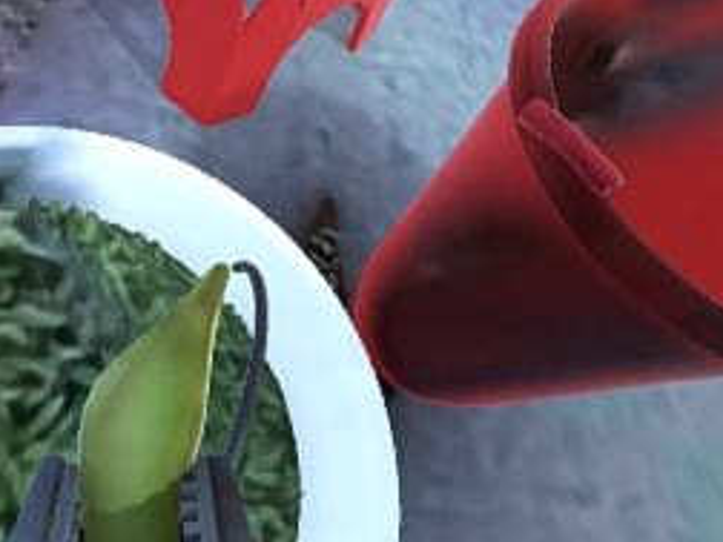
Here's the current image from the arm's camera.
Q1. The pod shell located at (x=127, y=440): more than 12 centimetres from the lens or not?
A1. no

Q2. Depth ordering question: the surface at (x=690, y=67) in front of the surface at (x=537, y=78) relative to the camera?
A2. no

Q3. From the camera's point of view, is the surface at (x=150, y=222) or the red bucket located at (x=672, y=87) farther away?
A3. the red bucket located at (x=672, y=87)

